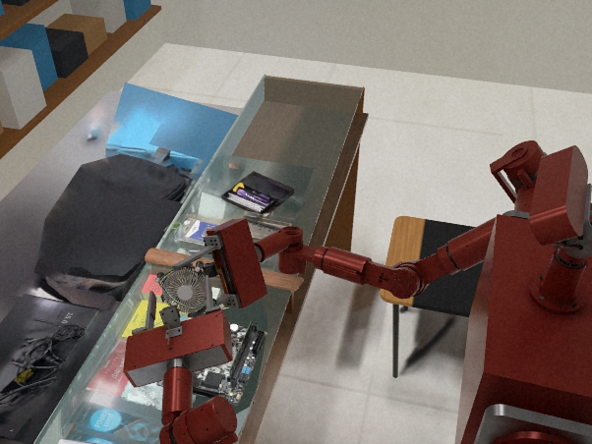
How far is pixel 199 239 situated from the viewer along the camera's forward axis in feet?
5.14

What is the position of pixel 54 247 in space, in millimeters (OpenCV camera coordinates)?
(-619, 64, 1639)

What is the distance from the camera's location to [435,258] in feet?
4.25

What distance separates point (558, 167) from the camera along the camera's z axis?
0.75 m

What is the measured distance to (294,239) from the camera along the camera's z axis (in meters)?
1.37

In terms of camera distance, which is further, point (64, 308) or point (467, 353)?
point (64, 308)

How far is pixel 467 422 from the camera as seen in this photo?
803 mm

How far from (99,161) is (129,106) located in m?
0.36

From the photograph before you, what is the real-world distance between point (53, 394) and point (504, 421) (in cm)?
99.1

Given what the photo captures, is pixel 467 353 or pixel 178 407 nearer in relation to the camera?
pixel 178 407

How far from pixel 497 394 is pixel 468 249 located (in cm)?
51.6

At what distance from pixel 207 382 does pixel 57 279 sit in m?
0.60

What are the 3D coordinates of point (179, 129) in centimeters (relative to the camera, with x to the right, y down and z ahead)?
(-38.3, -30.6, 210.2)

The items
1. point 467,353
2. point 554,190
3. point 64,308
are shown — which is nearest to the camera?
point 554,190

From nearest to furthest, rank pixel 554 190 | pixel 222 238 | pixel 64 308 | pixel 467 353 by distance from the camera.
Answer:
pixel 554 190
pixel 467 353
pixel 222 238
pixel 64 308

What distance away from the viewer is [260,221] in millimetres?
1610

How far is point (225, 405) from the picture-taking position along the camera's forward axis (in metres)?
0.87

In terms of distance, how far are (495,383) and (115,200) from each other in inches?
49.19

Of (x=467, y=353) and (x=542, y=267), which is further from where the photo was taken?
(x=467, y=353)

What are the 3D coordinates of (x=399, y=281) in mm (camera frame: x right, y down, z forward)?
(209, 120, 1286)

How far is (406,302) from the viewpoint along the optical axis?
1.85 meters

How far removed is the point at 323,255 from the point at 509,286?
0.59 m

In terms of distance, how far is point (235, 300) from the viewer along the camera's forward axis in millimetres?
1238
